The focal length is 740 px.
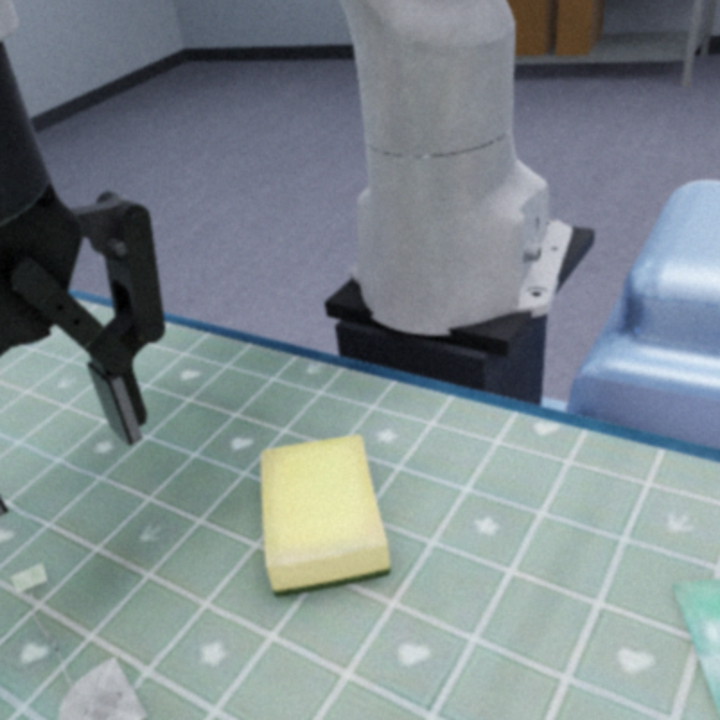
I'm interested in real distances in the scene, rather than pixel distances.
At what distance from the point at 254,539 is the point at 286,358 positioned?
20.1 cm

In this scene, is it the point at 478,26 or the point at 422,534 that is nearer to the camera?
the point at 422,534

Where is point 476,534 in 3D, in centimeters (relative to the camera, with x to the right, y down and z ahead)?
(6.9, 10.4, 43.7)

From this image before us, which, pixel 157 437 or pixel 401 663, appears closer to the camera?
pixel 401 663

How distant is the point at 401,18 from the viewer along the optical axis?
49.8 cm

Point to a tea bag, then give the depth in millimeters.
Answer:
[106, 704], 344 millimeters

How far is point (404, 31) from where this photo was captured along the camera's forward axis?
0.500 meters

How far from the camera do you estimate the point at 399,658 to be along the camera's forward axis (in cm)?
37.1

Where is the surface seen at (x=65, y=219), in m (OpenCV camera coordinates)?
(-0.109, -0.051, 0.269)

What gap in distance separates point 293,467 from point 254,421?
3.97 inches

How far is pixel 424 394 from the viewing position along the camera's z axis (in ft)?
1.821

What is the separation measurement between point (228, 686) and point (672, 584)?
0.239 metres

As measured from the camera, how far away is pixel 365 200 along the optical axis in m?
0.624

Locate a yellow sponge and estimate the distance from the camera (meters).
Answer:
(315, 532), 0.411 meters

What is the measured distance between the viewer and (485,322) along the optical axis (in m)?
0.604

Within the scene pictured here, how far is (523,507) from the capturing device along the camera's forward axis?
17.76 inches

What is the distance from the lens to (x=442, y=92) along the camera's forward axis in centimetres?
51.6

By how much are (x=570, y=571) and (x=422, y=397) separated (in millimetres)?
183

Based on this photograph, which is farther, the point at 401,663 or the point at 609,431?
the point at 609,431
